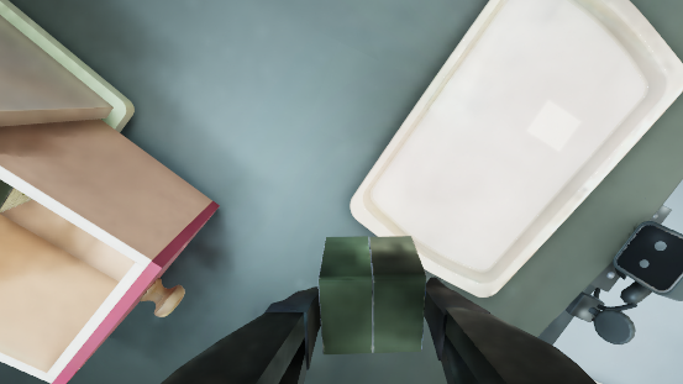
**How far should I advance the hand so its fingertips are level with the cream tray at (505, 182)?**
12.2 cm.

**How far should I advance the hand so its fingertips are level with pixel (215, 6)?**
13.8 cm.

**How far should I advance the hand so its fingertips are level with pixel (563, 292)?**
11.2 cm.

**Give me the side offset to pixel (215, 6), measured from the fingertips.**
10.1 cm to the left.

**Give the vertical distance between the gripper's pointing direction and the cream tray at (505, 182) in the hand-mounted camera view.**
0.4 cm up.

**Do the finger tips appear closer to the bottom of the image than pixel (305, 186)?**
Yes.

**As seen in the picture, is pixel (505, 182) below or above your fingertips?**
Above.

